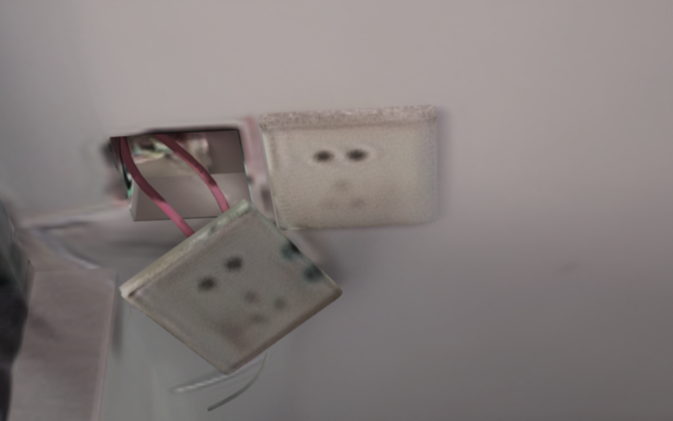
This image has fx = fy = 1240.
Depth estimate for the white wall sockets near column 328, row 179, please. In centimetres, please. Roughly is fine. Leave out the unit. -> 63
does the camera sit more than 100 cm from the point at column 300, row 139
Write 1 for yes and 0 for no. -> 0
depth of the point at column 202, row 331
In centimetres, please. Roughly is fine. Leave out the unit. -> 66
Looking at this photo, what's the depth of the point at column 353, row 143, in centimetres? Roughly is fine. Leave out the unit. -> 61
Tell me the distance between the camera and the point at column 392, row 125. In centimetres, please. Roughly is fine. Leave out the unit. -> 60
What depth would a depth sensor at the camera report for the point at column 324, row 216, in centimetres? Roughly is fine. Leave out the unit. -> 65
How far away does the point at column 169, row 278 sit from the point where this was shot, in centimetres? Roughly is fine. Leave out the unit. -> 63
